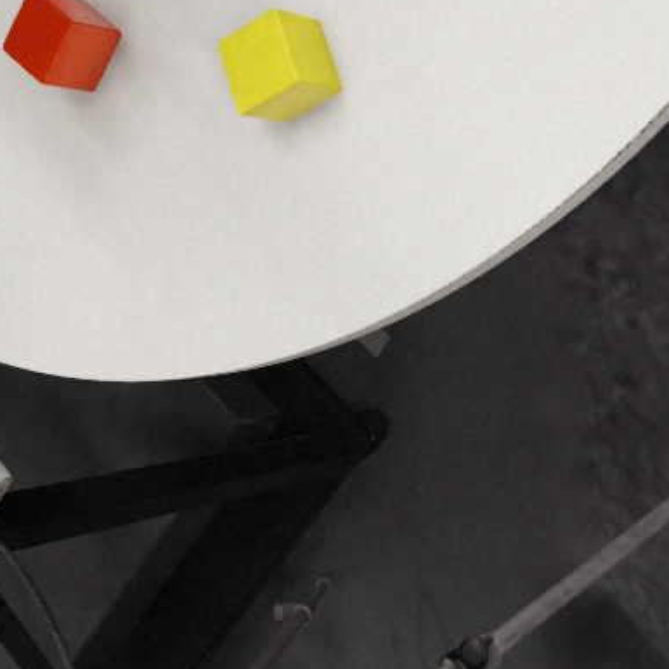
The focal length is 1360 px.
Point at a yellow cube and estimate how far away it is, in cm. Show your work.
Pixel: (278, 66)
Endpoints: (228, 82), (329, 48)
Size in pixels = sqrt((329 - 228)**2 + (82 - 48)**2) = 107 px
Physical size ~ 6.6 cm
Depth = focal length * physical size / size in pixels = 1360 * 6.6 / 107 = 83.9 cm
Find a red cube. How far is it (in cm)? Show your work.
Pixel: (51, 28)
Endpoints: (15, 18), (109, 64)
Size in pixels = sqrt((109 - 15)**2 + (64 - 18)**2) = 105 px
Physical size ~ 6.9 cm
Depth = focal length * physical size / size in pixels = 1360 * 6.9 / 105 = 89.4 cm
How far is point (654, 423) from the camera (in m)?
1.503
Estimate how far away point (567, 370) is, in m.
1.559
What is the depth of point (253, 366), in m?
0.881
